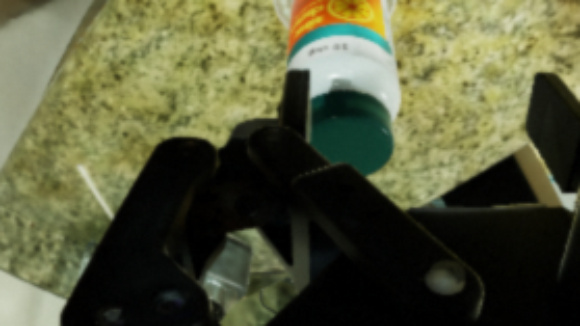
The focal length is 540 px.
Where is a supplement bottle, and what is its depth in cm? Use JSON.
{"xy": [339, 42], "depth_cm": 22.3}
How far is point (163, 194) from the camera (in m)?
0.098
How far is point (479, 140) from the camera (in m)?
0.664
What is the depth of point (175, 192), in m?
0.099
